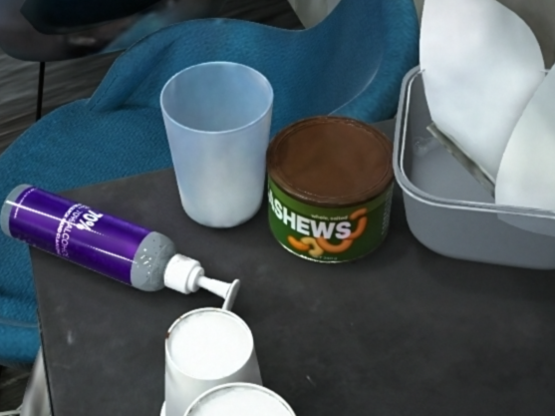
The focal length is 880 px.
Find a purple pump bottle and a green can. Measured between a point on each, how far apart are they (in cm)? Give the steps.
Purple pump bottle: pixel (49, 232), depth ~ 71.4 cm
Green can: pixel (309, 242), depth ~ 70.6 cm
Offset in the image plane ~ 21.0 cm
Depth offset = 71.4 - 70.6 = 0.8 cm
Straight-line distance = sqrt(offset in the image plane**2 + depth offset**2) = sqrt(21.0**2 + 0.8**2) = 21.0 cm
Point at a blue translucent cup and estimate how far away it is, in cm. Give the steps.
Location: (212, 105)
Edges: (217, 61), (217, 228)
Span in the image = 228 - 61 = 167 px
True span ~ 14.0 cm
Depth = focal length * true span / span in the image = 880 * 14.0 / 167 = 73.8 cm
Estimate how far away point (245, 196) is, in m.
0.727
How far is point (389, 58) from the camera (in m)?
1.025
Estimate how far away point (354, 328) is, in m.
0.672
